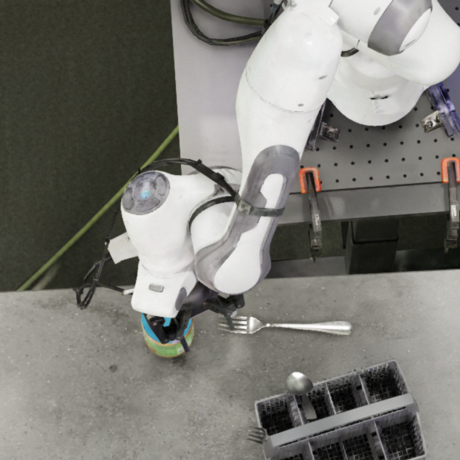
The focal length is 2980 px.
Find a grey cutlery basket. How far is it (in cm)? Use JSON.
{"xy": [288, 400], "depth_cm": 433.6}
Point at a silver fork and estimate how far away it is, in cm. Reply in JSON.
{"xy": [334, 326], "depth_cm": 442.9}
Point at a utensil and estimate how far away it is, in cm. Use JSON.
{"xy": [297, 381], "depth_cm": 424.7}
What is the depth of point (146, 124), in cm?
548.0
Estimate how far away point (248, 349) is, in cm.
442.4
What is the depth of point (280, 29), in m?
3.755
